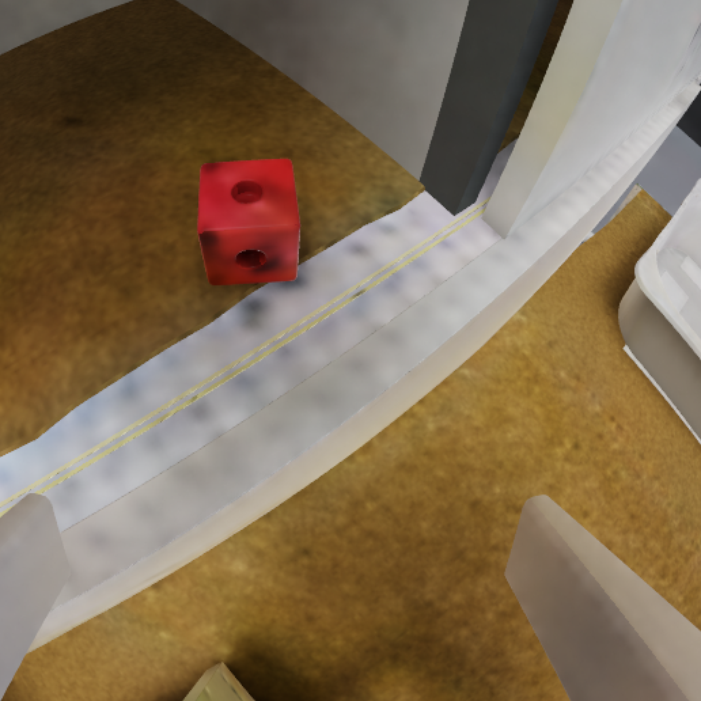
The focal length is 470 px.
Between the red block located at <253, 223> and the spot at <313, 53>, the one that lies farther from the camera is the spot at <313, 53>.
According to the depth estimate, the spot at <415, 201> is 20.8 centimeters from the camera.
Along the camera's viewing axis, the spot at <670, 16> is 14.0 centimeters out.
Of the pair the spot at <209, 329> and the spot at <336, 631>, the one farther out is the spot at <336, 631>.
